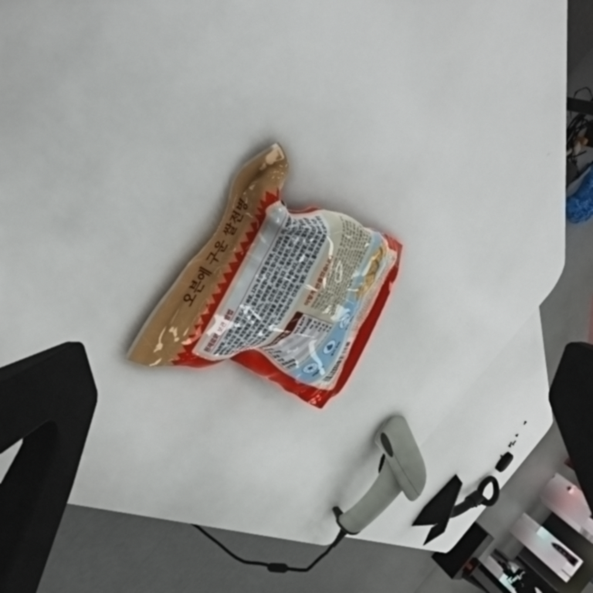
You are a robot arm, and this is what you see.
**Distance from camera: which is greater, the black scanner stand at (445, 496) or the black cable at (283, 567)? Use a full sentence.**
Checking the black scanner stand at (445, 496) against the black cable at (283, 567), the farther from the camera turns out to be the black scanner stand.

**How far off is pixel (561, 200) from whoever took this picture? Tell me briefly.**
The z-distance from the camera to pixel (561, 200) is 62.4 cm.

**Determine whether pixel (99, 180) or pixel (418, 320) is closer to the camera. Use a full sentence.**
Checking pixel (99, 180) against pixel (418, 320), the one with less depth is pixel (99, 180).

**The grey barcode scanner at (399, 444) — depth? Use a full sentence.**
Relative to the camera, the grey barcode scanner at (399, 444) sits at a depth of 59.4 cm.

